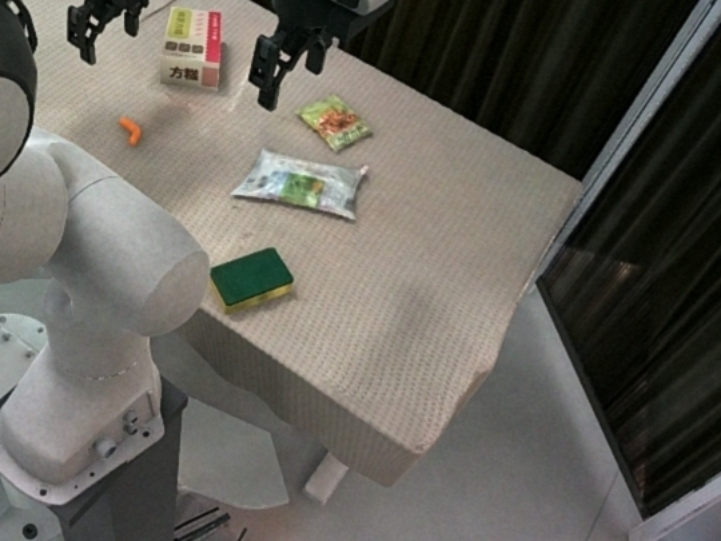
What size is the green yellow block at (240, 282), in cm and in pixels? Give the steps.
Physical size ~ 11.2 cm
Edges: (213, 293), (286, 266)
Size in the image = sqrt((286 - 213)**2 + (293 - 266)**2) = 78 px
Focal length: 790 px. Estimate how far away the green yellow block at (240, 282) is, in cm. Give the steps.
Distance from the camera = focal length * physical size / size in the image = 790 * 11.2 / 78 = 113.4 cm
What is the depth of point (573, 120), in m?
1.715
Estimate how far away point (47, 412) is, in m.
0.873
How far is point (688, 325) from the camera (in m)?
1.540
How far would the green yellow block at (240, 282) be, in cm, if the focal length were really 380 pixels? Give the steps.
Distance from the camera = focal length * physical size / size in the image = 380 * 11.2 / 78 = 54.6 cm
